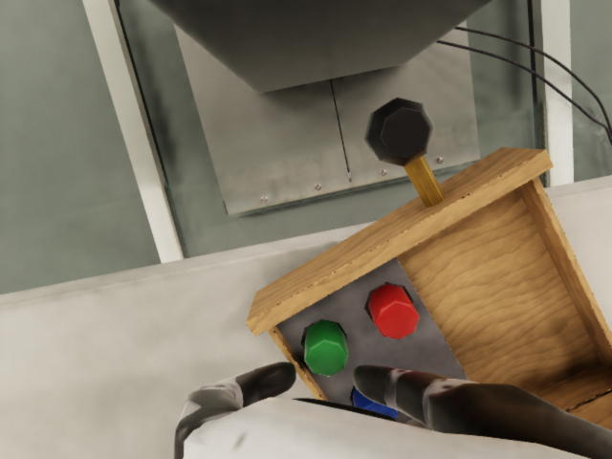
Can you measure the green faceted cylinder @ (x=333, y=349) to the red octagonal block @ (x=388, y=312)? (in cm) 2.9
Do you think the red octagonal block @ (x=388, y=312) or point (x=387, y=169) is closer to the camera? red octagonal block @ (x=388, y=312)
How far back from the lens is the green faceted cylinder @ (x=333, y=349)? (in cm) 15.8
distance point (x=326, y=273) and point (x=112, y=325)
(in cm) 12.6
